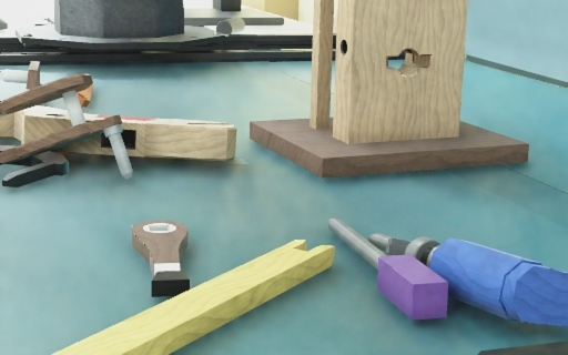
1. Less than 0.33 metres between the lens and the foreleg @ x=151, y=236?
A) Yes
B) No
B
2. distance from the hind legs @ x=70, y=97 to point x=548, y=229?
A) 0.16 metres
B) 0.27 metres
B
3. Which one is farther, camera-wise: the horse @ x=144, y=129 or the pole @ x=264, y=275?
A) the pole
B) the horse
B
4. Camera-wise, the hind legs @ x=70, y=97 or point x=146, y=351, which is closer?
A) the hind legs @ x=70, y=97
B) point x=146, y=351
B
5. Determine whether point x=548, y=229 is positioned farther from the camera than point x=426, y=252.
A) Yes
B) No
A
